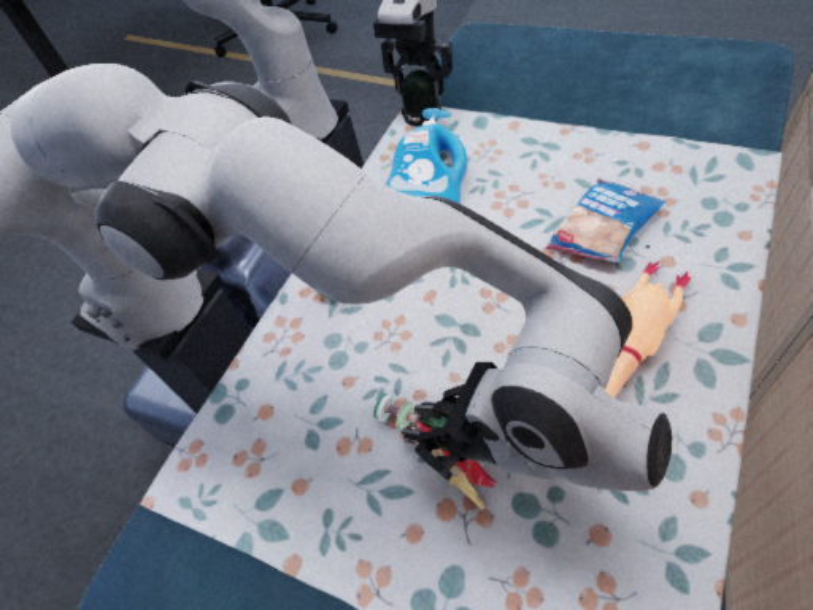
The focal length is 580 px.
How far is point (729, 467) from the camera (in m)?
0.714
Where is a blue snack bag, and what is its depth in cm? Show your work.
Location: (581, 234)
Endpoints: (578, 203), (629, 242)
Apparent size = sqrt((629 - 578)**2 + (242 - 203)**2) = 64 px
Physical size ~ 10.6 cm
Distance = focal length * physical size / apparent size = 580 * 10.6 / 64 = 96.1 cm
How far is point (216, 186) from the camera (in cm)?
47.6
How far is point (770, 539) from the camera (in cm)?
104.2
